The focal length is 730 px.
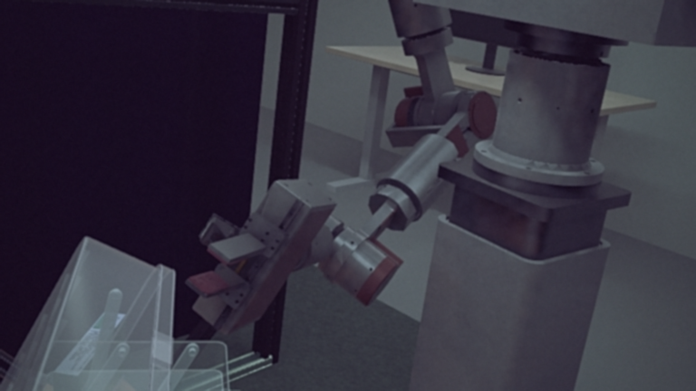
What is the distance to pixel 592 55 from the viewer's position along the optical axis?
2.279 ft

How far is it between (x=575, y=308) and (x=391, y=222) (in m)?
0.265

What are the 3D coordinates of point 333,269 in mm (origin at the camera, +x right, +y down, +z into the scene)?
(-17, 87, 859)

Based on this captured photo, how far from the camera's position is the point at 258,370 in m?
2.072

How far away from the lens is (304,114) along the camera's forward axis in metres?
1.897

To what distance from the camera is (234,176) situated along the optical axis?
2.152 meters

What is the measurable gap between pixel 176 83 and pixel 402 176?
1.136 meters

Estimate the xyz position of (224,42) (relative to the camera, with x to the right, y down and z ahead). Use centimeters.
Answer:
(-34.1, -42.3, 200.5)

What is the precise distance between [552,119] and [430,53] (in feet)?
1.270

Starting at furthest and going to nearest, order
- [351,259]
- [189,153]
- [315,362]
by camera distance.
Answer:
1. [315,362]
2. [189,153]
3. [351,259]

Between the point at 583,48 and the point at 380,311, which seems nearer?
the point at 583,48

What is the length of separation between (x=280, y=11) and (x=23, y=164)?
0.700 meters

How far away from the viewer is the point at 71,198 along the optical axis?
181.2 cm

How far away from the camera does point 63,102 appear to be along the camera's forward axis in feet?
5.712

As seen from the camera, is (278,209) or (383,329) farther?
(383,329)

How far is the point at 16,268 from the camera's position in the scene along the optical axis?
175.1 centimetres

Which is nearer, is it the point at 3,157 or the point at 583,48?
the point at 583,48

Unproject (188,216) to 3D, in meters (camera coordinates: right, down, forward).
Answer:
(-0.458, 0.061, 2.094)

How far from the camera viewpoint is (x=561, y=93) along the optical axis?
27.52 inches

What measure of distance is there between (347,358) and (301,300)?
39.3 cm

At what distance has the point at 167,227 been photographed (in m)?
2.025

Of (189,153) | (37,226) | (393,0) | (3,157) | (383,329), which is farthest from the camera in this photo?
(383,329)

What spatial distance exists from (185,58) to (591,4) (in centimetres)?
144.8
